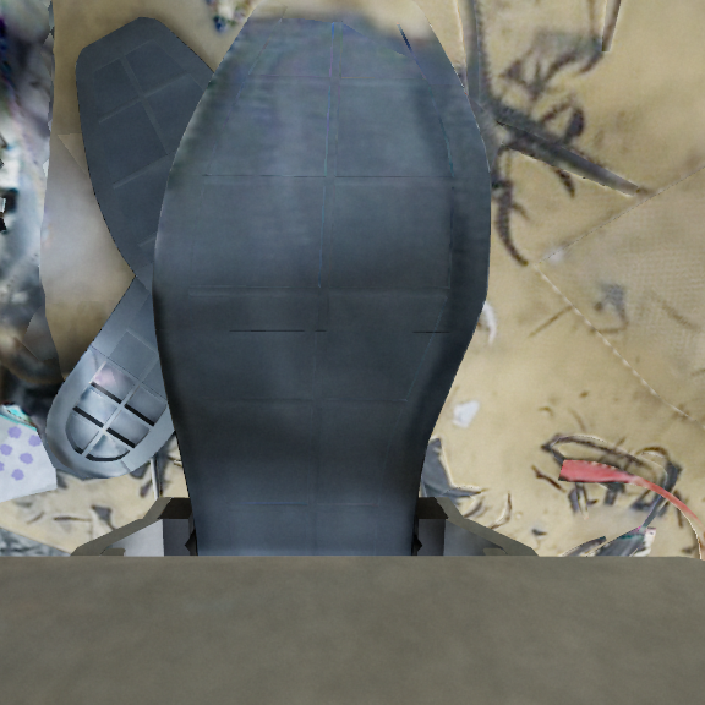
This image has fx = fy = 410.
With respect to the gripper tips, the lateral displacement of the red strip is 18.9 centimetres to the right.
